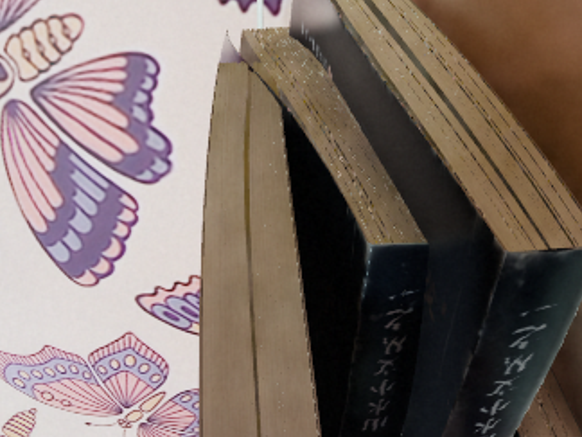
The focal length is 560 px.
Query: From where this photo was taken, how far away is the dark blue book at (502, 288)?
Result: 53 mm
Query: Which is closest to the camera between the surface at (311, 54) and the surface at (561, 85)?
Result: the surface at (561, 85)
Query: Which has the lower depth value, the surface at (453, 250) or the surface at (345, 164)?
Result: the surface at (453, 250)
